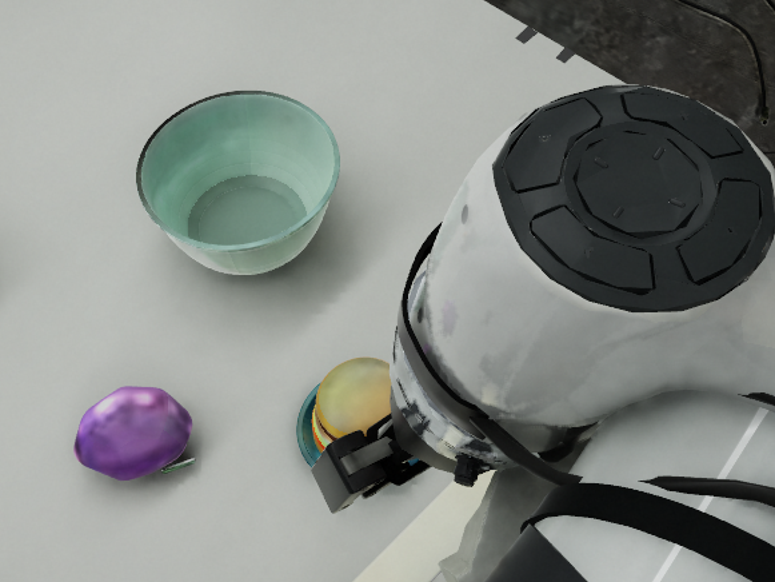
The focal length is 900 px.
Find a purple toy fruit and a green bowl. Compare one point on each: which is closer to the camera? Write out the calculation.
Purple toy fruit: pixel (126, 445), depth ≈ 63.3 cm
Green bowl: pixel (218, 188), depth ≈ 79.9 cm
Comparison: 63.3 < 79.9
Closer: purple toy fruit
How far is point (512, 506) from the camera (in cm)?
37.0
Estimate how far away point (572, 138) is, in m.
0.239
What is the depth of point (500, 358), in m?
0.264
